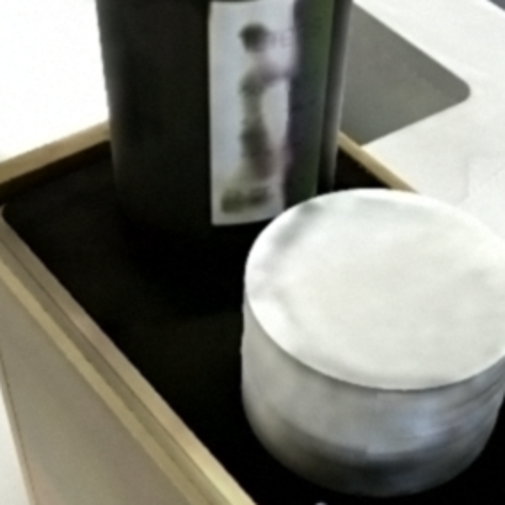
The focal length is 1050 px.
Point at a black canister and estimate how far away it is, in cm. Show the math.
Pixel: (184, 48)
Edge pixels: (101, 55), (346, 55)
Apparent span = 346 - 101 = 245 px
True span ≈ 6.1 cm
Depth = focal length × true span / apparent span = 1050 × 6.1 / 245 = 26.1 cm
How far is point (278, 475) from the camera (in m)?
0.246
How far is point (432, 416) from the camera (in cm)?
22.2
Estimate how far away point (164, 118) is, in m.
0.259
